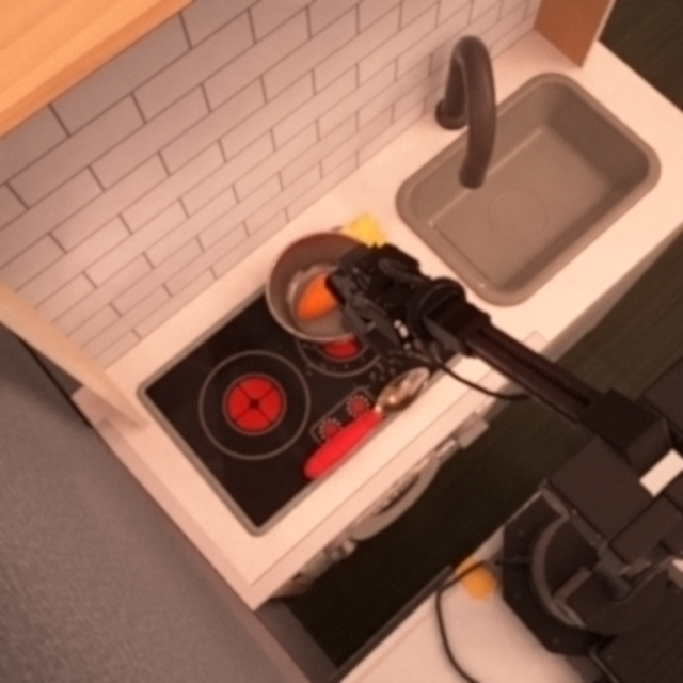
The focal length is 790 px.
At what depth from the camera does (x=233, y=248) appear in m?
0.820

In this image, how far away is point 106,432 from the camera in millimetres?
802

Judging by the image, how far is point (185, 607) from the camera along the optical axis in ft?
1.852

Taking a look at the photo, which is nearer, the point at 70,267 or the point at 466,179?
the point at 70,267

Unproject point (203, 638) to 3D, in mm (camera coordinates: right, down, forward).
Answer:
(-95, 204, 541)

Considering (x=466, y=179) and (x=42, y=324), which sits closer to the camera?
(x=42, y=324)

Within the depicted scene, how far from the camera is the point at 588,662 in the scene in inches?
28.05

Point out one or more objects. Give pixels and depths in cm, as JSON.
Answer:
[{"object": "spoon", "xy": [404, 390], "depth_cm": 80.1}, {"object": "cable", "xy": [456, 664], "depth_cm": 72.5}]

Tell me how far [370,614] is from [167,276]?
71.3cm

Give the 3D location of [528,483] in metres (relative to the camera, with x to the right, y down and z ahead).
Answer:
(0.306, 0.233, 1.293)

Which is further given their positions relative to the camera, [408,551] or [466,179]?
[408,551]

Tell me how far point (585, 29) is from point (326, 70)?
1.164ft

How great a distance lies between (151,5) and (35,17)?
0.055 m

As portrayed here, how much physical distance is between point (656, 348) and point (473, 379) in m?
0.681

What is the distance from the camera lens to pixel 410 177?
2.881 ft

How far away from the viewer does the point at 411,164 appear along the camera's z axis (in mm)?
887

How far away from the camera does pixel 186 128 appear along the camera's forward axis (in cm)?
60.3

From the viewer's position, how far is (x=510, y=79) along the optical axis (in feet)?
3.012
